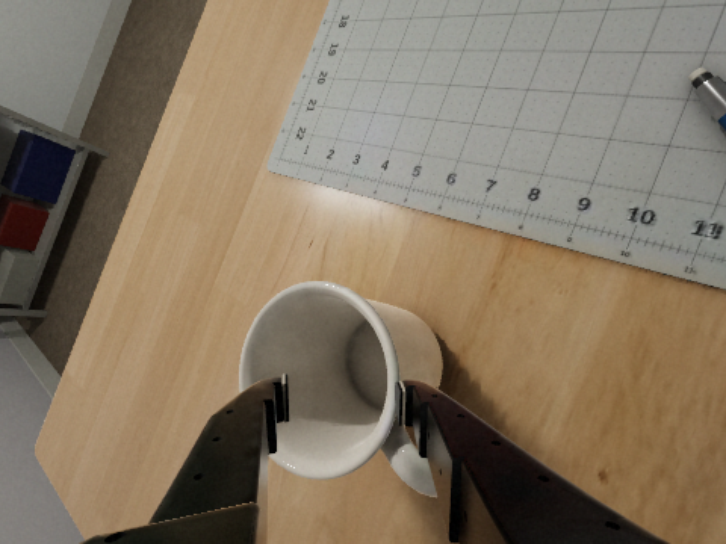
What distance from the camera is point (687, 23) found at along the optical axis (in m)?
0.183

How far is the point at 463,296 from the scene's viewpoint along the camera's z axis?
0.211m

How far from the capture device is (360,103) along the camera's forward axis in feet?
0.874

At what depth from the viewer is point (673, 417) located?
0.162 m

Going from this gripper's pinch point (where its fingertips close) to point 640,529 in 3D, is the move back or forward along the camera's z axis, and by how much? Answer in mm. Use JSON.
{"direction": "back", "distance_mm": 55}

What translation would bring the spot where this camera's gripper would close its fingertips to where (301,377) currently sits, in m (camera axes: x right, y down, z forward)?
(-0.031, 0.024, 0.087)

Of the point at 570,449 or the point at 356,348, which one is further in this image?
the point at 356,348

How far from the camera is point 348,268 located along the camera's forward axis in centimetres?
25.0

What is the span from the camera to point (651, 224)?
6.89 inches

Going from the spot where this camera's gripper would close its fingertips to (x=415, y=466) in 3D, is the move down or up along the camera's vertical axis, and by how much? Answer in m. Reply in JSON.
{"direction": "down", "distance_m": 0.035}

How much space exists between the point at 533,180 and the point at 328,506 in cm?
24.5

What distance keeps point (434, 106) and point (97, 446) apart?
1.486 ft

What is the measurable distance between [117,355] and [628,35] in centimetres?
49.3

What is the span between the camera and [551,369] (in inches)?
7.30

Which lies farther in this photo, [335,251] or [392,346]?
[335,251]

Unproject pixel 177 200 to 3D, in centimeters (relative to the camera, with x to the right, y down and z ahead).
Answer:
(-19.6, -7.6, 35.4)

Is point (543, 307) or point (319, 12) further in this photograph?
point (319, 12)

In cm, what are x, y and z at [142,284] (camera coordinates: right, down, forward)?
(-23.6, 1.4, 35.6)

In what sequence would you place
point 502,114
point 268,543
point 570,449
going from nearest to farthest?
point 570,449
point 502,114
point 268,543

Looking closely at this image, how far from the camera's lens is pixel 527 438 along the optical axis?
0.606 feet

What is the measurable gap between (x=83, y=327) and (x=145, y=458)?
0.615ft

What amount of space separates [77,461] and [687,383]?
20.38 inches

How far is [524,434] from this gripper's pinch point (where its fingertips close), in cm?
13.6

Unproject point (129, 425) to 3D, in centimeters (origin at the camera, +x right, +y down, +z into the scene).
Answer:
(-23.1, 15.1, 32.8)

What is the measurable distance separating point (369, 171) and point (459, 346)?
139 mm

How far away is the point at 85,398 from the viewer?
0.368m

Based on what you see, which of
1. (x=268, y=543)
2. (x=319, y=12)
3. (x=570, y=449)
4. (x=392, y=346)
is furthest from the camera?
(x=319, y=12)
